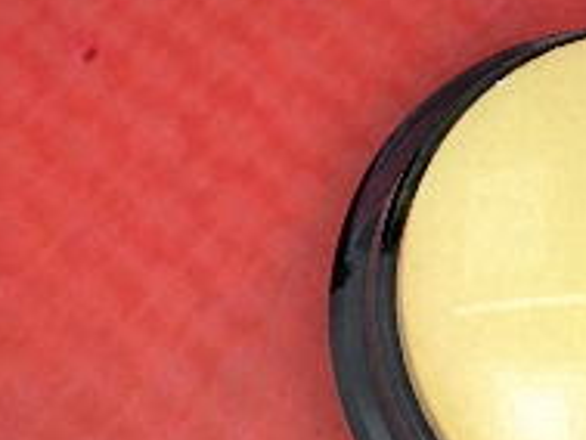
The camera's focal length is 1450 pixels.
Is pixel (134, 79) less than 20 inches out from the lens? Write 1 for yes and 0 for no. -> 1
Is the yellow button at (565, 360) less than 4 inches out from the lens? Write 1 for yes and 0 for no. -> 0
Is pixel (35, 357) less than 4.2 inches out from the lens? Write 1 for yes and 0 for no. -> 0
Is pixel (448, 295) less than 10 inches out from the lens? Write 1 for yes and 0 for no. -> 1
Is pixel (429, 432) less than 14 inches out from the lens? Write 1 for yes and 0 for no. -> 1
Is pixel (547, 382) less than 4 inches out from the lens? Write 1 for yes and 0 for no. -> 0
